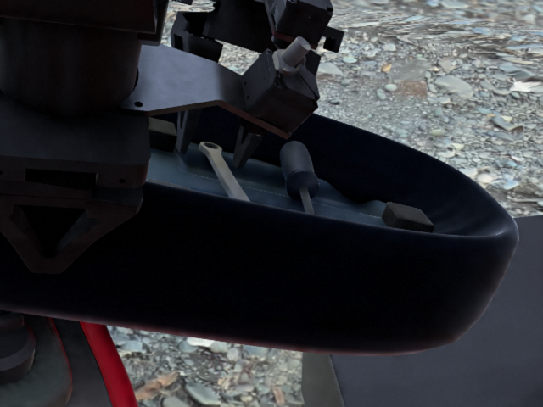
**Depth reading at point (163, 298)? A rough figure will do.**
44 centimeters

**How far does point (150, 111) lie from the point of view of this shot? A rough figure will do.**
36 centimeters

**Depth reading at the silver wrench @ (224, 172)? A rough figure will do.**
57 centimeters

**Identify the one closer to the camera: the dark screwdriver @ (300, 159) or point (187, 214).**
point (187, 214)

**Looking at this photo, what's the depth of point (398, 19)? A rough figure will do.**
211 centimeters

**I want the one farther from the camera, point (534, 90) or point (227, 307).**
point (534, 90)

